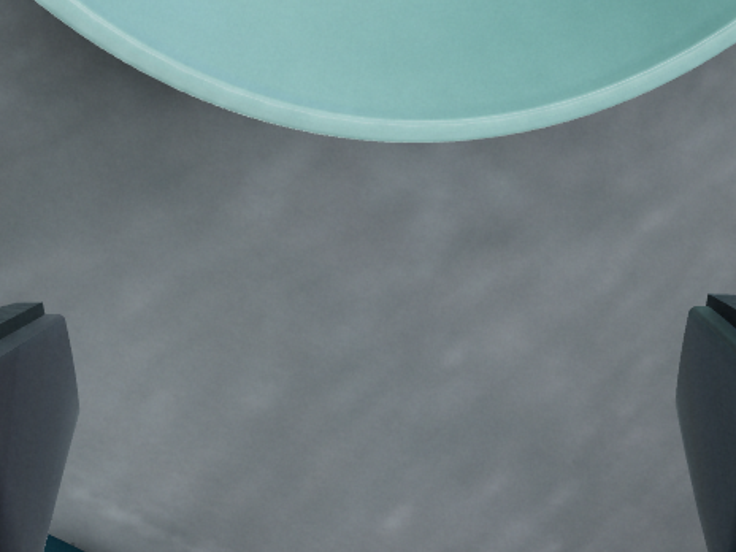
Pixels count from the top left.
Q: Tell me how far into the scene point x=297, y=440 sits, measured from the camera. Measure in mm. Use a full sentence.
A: The distance between the lens and point x=297, y=440 is 212 mm.
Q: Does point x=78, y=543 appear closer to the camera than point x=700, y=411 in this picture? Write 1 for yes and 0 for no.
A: 0
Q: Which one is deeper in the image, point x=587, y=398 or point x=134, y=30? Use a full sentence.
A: Between point x=134, y=30 and point x=587, y=398, the one lying at greater depth is point x=587, y=398.
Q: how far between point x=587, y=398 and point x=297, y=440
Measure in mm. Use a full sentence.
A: The straight-line distance between point x=587, y=398 and point x=297, y=440 is 59 mm.
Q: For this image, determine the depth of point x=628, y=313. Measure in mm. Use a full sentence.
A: Seen from the camera, point x=628, y=313 lies at a depth of 212 mm.
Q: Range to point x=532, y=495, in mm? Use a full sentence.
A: In camera coordinates, point x=532, y=495 has a depth of 230 mm.
